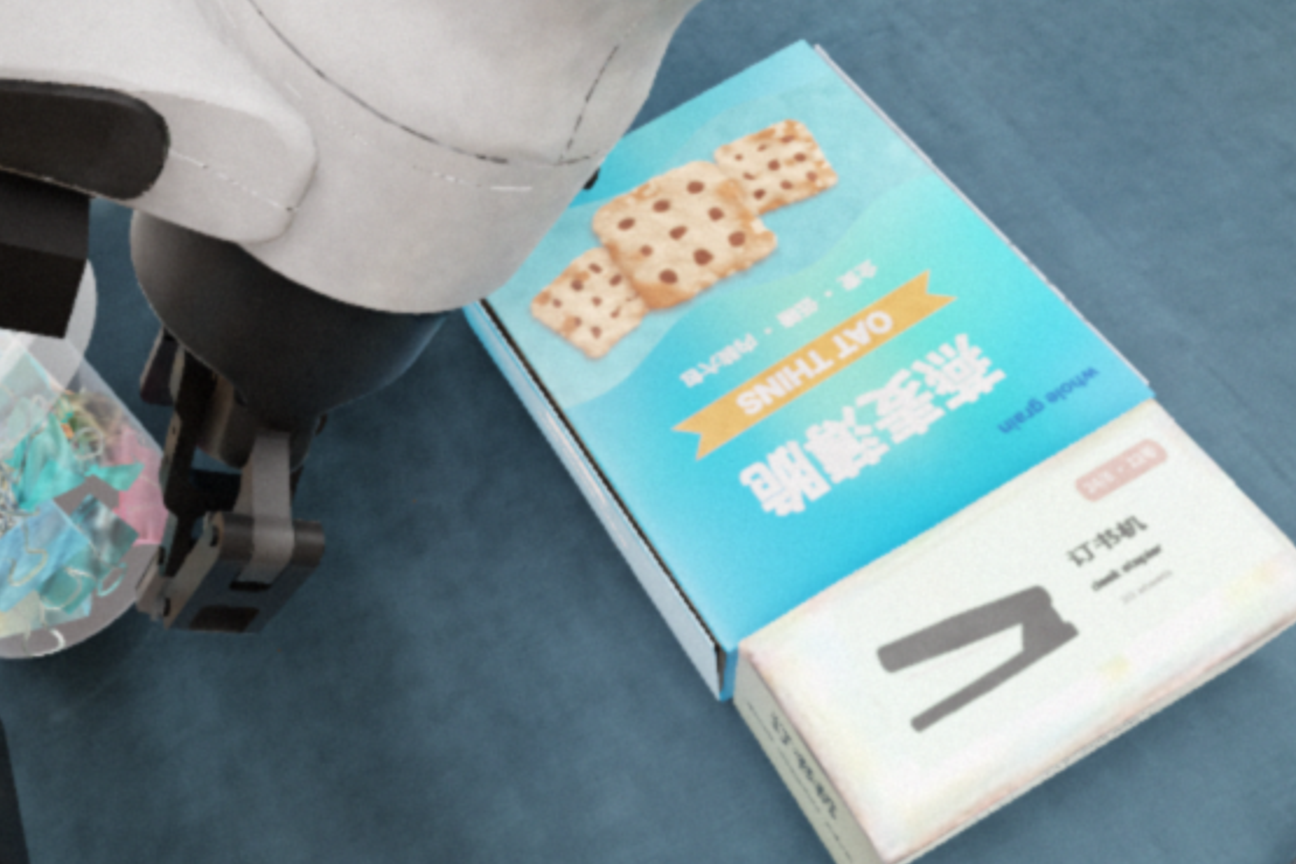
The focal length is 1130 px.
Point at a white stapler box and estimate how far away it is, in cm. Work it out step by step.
Location: (1159, 568)
Endpoints: (782, 777), (1246, 495)
Size in the image = sqrt((1246 - 782)^2 + (777 - 495)^2) = 543 px
True size ≈ 13.3 cm
Distance = focal length * true size / size in the image = 1130 * 13.3 / 543 = 27.7 cm
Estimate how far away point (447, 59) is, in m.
0.177
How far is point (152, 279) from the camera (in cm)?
24.9
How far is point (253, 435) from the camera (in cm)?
27.0
